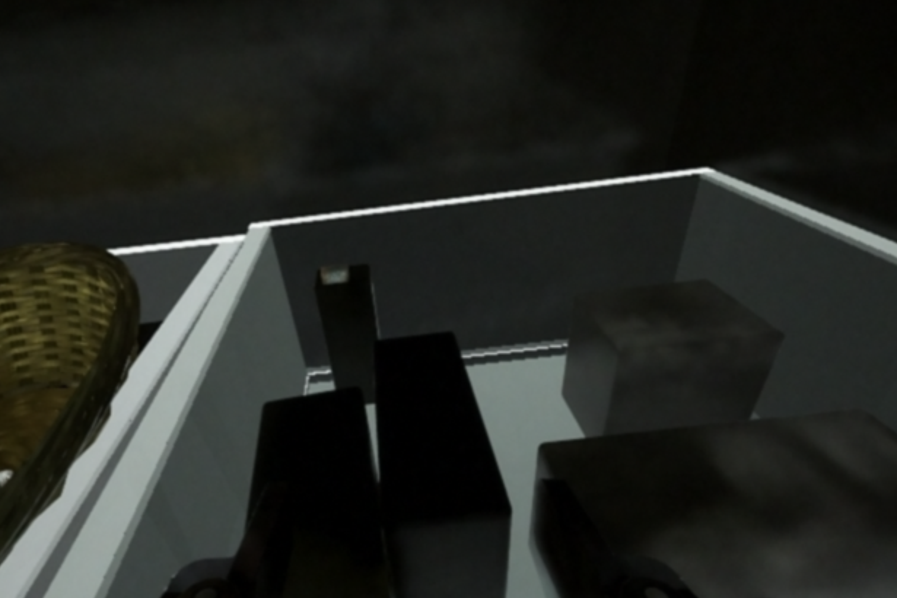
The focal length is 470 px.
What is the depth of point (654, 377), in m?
0.225
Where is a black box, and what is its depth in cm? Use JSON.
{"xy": [445, 518], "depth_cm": 13.9}
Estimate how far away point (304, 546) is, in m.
0.136
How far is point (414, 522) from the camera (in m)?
0.139
